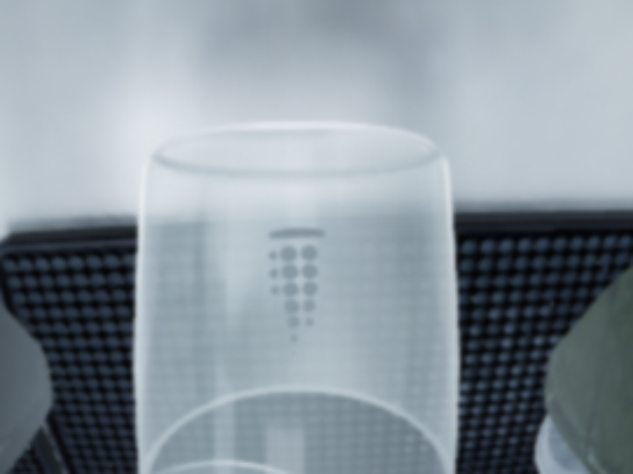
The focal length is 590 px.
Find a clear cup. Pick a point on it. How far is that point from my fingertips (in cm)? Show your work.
Where the fingertips would meet: at (292, 340), depth ≈ 9.3 cm
Clear cup: at (360, 295), depth ≈ 10.4 cm
Forward = object depth − fingertip depth = 10.4 − 9.3 = 1.1 cm
Right of the fingertips ≈ 1.2 cm
Down from the fingertips ≈ -0.7 cm
Distance = √(forward² + right² + down²) = √(1.1² + 1.2² + (-0.7)²) = 1.8 cm
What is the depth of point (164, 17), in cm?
15.2
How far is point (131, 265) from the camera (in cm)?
18.1
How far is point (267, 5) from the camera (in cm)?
15.1
